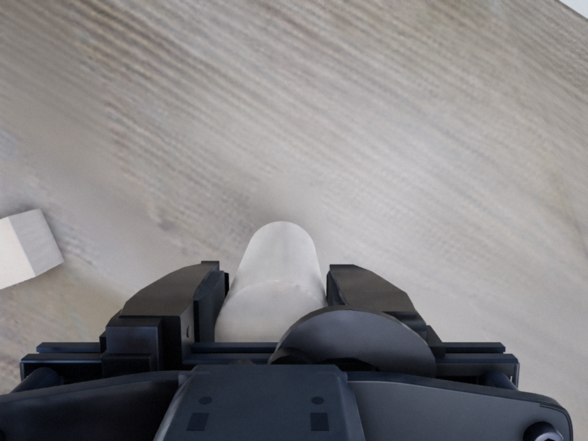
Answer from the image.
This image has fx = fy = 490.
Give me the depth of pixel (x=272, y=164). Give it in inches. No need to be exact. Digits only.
9
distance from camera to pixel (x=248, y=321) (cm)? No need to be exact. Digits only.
12
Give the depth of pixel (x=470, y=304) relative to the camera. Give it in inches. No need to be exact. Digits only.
10
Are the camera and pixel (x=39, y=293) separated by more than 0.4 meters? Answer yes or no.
No.
